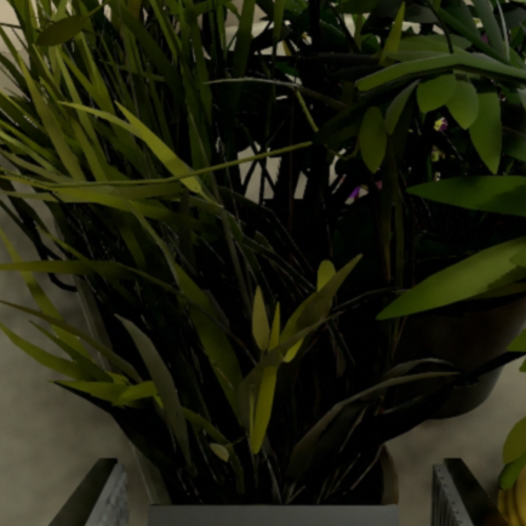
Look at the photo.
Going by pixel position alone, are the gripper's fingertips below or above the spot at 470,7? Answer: In the camera image, the gripper's fingertips are below the spot at 470,7.
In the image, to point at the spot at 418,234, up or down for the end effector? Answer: That's a move up.
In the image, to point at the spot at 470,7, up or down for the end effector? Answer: That's a move up.
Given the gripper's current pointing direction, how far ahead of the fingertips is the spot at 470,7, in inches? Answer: 1.5 inches from the fingertips.
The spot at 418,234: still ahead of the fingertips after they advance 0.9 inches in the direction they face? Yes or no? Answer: yes
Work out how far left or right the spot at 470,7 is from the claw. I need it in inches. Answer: Approximately 2.2 inches right.
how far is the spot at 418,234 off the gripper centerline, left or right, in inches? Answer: 1.7 inches right.
